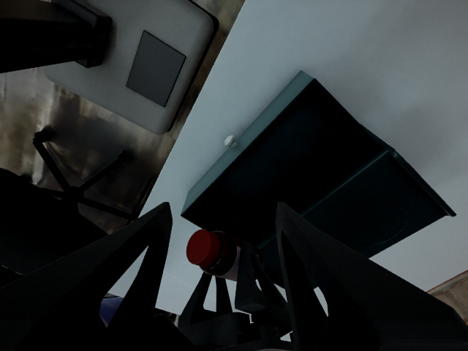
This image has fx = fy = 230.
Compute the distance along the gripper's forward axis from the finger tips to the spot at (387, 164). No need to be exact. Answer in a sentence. Measured along the approach axis, the fingertips are short of the spot at (387, 164) by 12cm.
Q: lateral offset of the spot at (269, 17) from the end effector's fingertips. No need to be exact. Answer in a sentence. In the left-right direction, the spot at (269, 17) is displaced from the claw by 4cm to the right.
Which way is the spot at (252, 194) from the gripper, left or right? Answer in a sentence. The lateral correction needed for the spot at (252, 194) is to the right.
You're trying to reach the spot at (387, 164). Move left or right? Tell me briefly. The spot at (387, 164) is positioned to the gripper's right.
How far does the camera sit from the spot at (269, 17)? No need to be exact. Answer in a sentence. In this image, the depth of the spot at (269, 17) is roughly 24cm.
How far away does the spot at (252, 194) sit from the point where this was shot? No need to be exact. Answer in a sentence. The camera's distance to the spot at (252, 194) comes out to 36cm.
